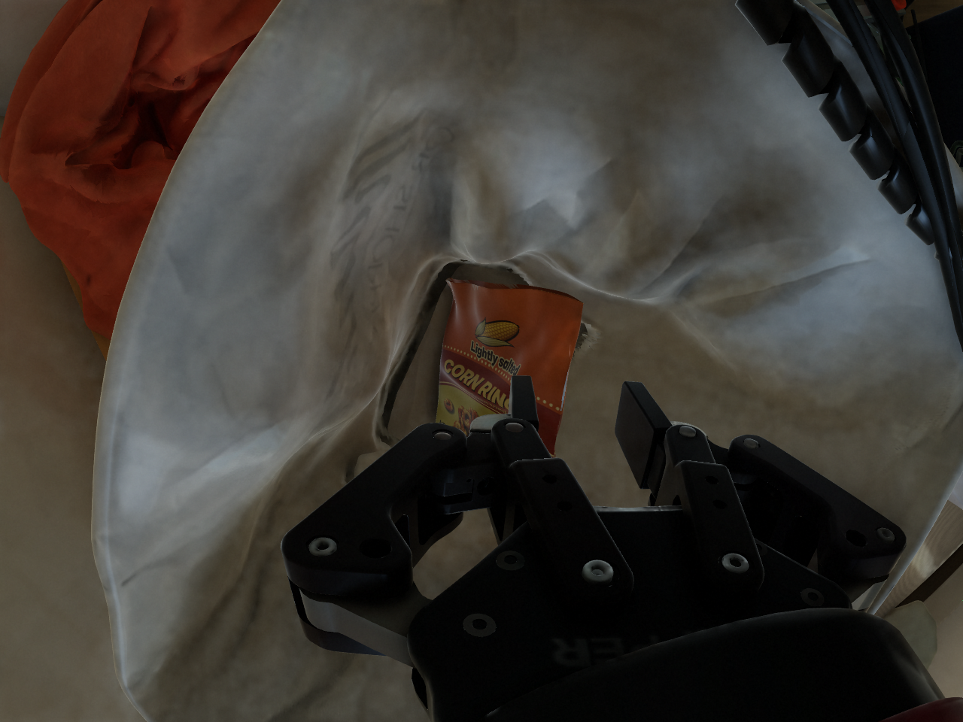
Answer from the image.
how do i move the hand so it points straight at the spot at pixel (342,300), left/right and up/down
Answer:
Relative to where the gripper currently aims, the spot at pixel (342,300) lies 8.5cm to the left and 3.5cm up.
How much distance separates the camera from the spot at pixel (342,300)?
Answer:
In camera coordinates, the spot at pixel (342,300) has a depth of 17.2cm.
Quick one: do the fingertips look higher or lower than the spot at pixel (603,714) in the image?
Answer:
In the image, the fingertips appear higher than the spot at pixel (603,714).
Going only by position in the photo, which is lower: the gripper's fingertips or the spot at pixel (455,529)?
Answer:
The spot at pixel (455,529) is lower in the photo.
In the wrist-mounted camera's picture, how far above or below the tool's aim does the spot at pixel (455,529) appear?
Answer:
To line the gripper up with the spot at pixel (455,529) in its own frame, it must move 9.9cm down.
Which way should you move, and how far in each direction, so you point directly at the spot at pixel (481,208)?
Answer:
Aligning the claw with the spot at pixel (481,208) in the gripper frame takes 3.4cm to the left and 6.6cm up.
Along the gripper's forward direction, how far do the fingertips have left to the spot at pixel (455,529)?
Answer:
Projected onto the approach axis, the distance from the fingertips to the spot at pixel (455,529) comes to 4.6cm.
